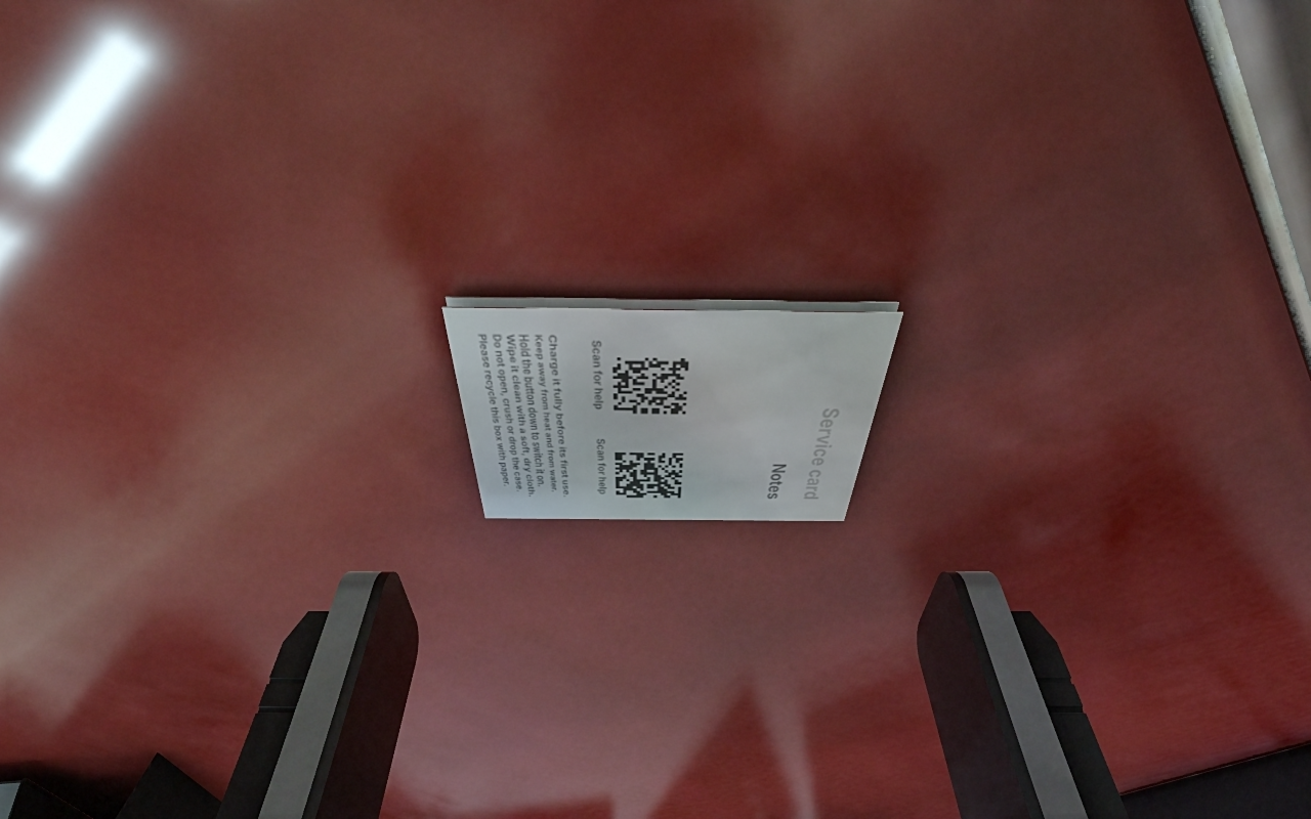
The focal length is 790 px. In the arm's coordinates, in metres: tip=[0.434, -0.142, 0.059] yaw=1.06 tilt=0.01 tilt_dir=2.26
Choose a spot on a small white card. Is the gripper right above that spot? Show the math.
Small white card: at (753, 453)
Spot straight below the gripper: (665, 469)
Gap right in the image ≈ 0.015 m
Gap up in the image ≈ 0.005 m
Image right, in the arm's axes = (cos(yaw), sin(yaw)) = (cos(1.06), sin(1.06)) = (0.489, 0.872)
Image up, in the arm's axes = (-sin(yaw), cos(yaw)) = (-0.872, 0.489)
Move = gap right · image right + gap up · image up = 0.015 · (0.489, 0.872) + 0.005 · (-0.872, 0.489) = (0.003, 0.016) m
Goal = tip + move = (0.434, -0.142) + (0.003, 0.016) = (0.437, -0.126) m
Distance to move = √(0.003² + 0.016²) = 0.016 m
Lined up (within 0.02 m)? 0.016 < 0.02, so yes
